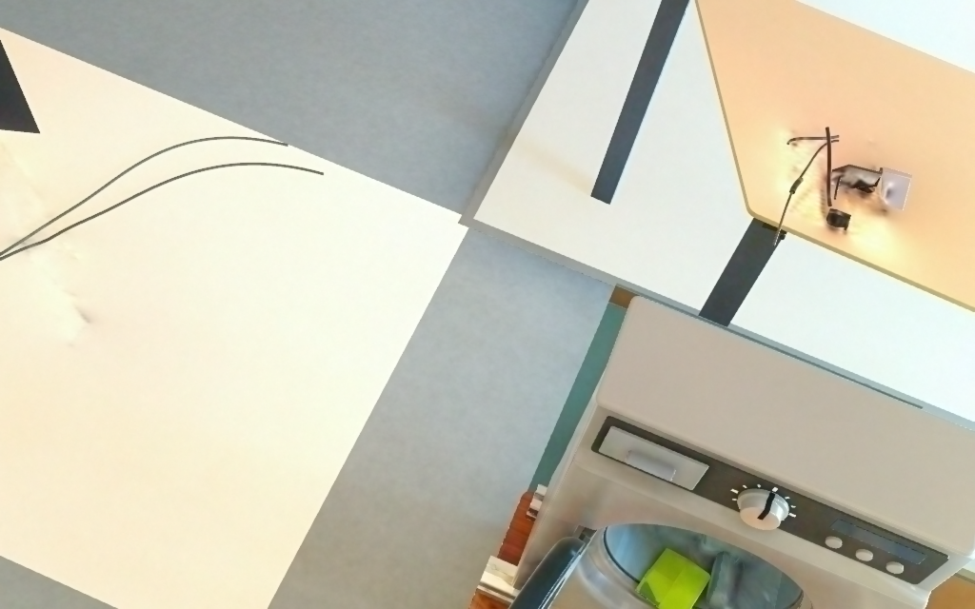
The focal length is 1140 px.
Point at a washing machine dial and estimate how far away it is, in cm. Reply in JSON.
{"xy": [761, 512], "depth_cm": 110.1}
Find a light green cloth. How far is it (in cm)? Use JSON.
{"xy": [661, 589], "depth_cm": 138.4}
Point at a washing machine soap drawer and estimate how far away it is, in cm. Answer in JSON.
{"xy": [661, 457], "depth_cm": 111.7}
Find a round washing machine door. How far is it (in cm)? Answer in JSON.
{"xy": [527, 598], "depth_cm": 111.6}
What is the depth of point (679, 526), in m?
1.184
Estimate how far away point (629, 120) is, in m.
2.671
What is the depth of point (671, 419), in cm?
109.4
